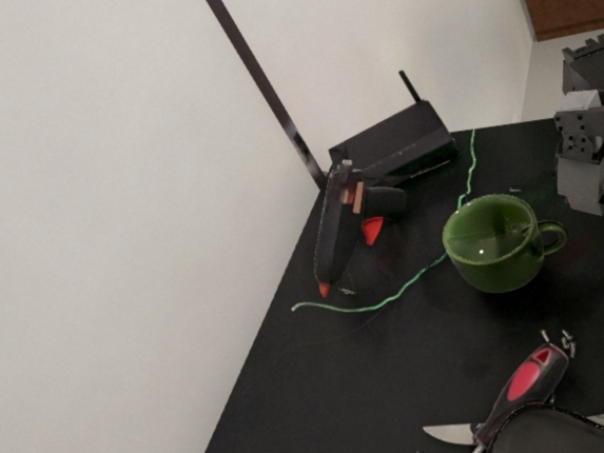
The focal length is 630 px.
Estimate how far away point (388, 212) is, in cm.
80.0
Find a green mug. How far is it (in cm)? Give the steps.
Location: (476, 237)
Opposite edges: (462, 205), (537, 273)
Size in pixels = √((537 − 462)² + (273 − 205)²) = 101 px
True size ≈ 10.3 cm
Depth = focal length × true size ÷ size in pixels = 630 × 10.3 ÷ 101 = 64.2 cm
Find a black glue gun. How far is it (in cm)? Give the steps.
Location: (343, 213)
Opposite edges: (317, 281), (370, 187)
Size in pixels = √((370 − 317)² + (281 − 187)²) = 108 px
True size ≈ 13.1 cm
Depth = focal length × true size ÷ size in pixels = 630 × 13.1 ÷ 108 = 76.4 cm
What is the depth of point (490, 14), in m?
1.998
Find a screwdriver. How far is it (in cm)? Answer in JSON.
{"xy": [538, 387], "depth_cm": 54.6}
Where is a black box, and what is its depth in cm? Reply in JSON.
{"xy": [414, 145], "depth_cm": 88.0}
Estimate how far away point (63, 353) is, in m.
0.582
